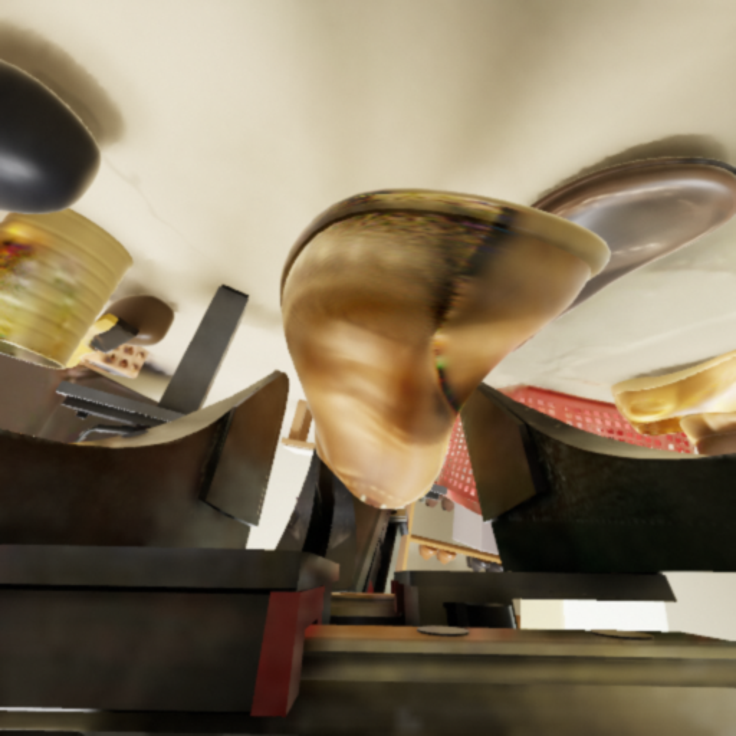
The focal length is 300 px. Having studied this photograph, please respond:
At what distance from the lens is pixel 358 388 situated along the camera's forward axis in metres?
0.126

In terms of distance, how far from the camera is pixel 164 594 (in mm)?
27

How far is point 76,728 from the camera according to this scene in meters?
0.026

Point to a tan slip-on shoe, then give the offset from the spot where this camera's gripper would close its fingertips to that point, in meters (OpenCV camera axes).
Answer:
(465, 288), offset (0.016, -0.016, -0.089)

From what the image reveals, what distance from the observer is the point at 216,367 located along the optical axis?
0.393m

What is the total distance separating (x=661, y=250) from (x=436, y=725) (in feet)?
0.905

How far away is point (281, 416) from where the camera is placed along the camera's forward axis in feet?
0.459

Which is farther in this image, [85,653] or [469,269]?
[469,269]

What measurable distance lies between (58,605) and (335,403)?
0.118 metres

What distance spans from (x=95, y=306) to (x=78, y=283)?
35 millimetres

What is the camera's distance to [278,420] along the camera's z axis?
0.136 meters

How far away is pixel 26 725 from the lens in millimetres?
26

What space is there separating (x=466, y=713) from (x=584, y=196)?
0.811 feet

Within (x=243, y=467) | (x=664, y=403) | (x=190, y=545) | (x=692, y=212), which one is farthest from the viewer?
(x=664, y=403)

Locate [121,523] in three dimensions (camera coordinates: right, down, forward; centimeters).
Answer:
(-4.6, 2.9, 5.6)

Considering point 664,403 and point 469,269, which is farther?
point 664,403

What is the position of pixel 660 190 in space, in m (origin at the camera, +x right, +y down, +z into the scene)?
(0.161, -0.098, 0.163)

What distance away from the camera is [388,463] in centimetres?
14.6
